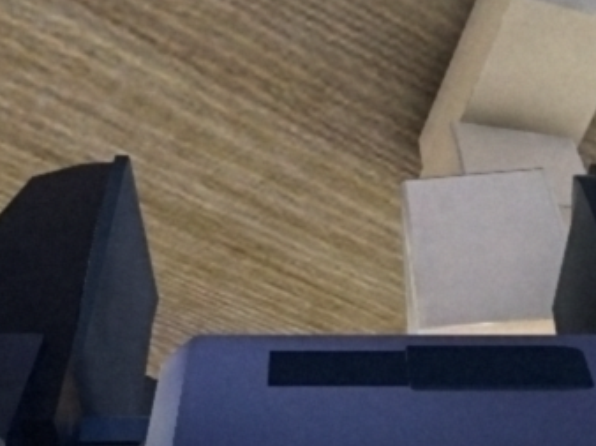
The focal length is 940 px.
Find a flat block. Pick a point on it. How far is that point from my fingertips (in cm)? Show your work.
Where the fingertips would meet: at (358, 229), depth ≈ 12.5 cm
Flat block: at (543, 44), depth ≈ 20.6 cm
Forward = object depth - fingertip depth = 20.6 - 12.5 = 8.1 cm
Right of the fingertips ≈ 4.4 cm
Down from the fingertips ≈ -3.6 cm
Distance = √(forward² + right² + down²) = √(8.1² + 4.4² + (-3.6)²) = 9.9 cm
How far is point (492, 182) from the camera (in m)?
0.18
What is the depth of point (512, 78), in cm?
21.1
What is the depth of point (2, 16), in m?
0.24
